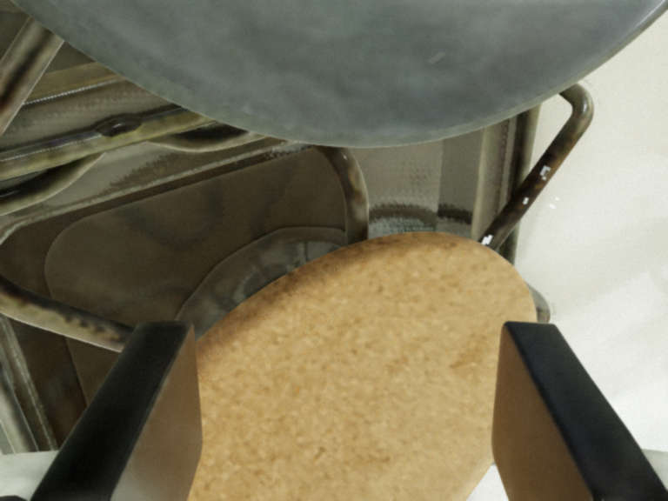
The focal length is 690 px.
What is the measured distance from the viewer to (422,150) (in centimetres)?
28.3

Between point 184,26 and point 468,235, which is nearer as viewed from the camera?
point 184,26

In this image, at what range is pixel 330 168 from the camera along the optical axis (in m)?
0.262

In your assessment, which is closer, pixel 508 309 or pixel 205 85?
pixel 205 85

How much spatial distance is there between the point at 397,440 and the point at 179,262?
102mm

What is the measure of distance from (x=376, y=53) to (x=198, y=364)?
92 mm

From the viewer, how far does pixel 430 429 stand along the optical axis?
0.262m

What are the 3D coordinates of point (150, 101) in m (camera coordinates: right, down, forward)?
(-0.050, -0.040, 0.187)

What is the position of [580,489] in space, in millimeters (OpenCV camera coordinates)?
(23, 22, 63)

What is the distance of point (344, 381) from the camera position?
217mm

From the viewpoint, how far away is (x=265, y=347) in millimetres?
190

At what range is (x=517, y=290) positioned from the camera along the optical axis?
24.7 cm

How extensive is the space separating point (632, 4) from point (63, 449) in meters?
0.148

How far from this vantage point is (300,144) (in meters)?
0.246

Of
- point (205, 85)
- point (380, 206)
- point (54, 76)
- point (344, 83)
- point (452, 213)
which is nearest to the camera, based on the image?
point (205, 85)

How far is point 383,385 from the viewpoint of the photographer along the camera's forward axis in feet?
0.755
